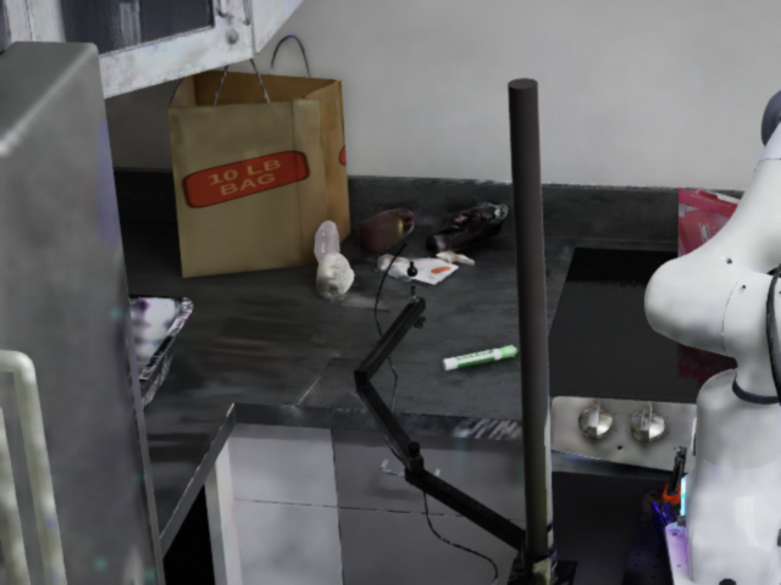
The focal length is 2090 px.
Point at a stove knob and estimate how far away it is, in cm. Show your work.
Pixel: (647, 425)
Edge pixels: (636, 413), (658, 437)
Apparent size = √((658 − 636)² + (437 − 413)²) = 33 px
Actual size ≈ 5.1 cm
Depth = focal length × actual size / apparent size = 2090 × 5.1 / 33 = 323.0 cm
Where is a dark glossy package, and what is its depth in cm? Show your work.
Pixel: (459, 228)
Edge pixels: (426, 242), (506, 215)
Apparent size = √((506 − 426)² + (242 − 215)²) = 84 px
Actual size ≈ 15.3 cm
Depth = focal length × actual size / apparent size = 2090 × 15.3 / 84 = 380.7 cm
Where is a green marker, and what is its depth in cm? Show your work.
Pixel: (464, 358)
Edge pixels: (443, 365), (500, 353)
Apparent size = √((500 − 443)² + (365 − 353)²) = 58 px
Actual size ≈ 9.6 cm
Depth = focal length × actual size / apparent size = 2090 × 9.6 / 58 = 345.9 cm
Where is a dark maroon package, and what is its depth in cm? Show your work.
Pixel: (380, 237)
Edge pixels: (358, 245), (413, 213)
Apparent size = √((413 − 358)² + (245 − 213)²) = 64 px
Actual size ≈ 11.4 cm
Depth = focal length × actual size / apparent size = 2090 × 11.4 / 64 = 372.3 cm
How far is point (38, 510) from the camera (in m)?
1.979
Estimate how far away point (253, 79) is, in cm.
369.3
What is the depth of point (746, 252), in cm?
260.6
